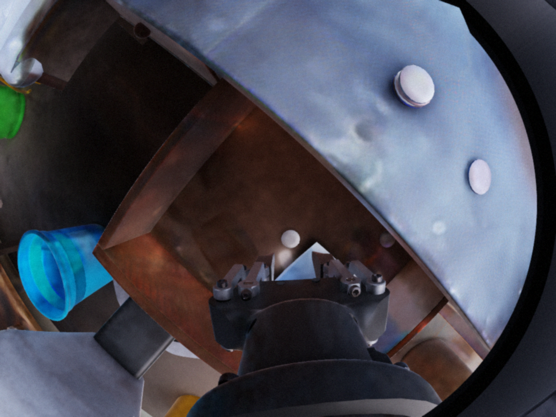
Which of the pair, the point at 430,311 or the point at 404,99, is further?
the point at 430,311

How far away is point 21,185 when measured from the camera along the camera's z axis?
0.892m

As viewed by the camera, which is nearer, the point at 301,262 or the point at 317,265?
the point at 317,265

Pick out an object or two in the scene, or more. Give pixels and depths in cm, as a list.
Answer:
- blue bucket (72, 278): 59.2 cm
- small white disc (416, 76): 11.9 cm

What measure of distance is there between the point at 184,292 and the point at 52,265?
94.3 cm

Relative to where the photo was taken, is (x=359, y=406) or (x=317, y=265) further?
(x=317, y=265)

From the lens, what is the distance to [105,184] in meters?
0.874

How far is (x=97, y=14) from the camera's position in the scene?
28.2 cm

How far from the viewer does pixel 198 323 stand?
10.48 inches

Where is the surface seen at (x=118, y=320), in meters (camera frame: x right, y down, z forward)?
(-0.319, 0.224, 0.397)

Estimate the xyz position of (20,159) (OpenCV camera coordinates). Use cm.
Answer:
(-148.0, -28.0, 87.8)

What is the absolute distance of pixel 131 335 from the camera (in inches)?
15.62

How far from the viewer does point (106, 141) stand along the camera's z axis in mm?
857

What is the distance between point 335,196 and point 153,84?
0.899m

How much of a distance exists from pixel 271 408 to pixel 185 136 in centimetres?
23.0

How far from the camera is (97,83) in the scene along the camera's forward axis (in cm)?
83.3

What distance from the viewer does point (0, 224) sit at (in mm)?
923

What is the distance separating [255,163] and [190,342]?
0.233 metres
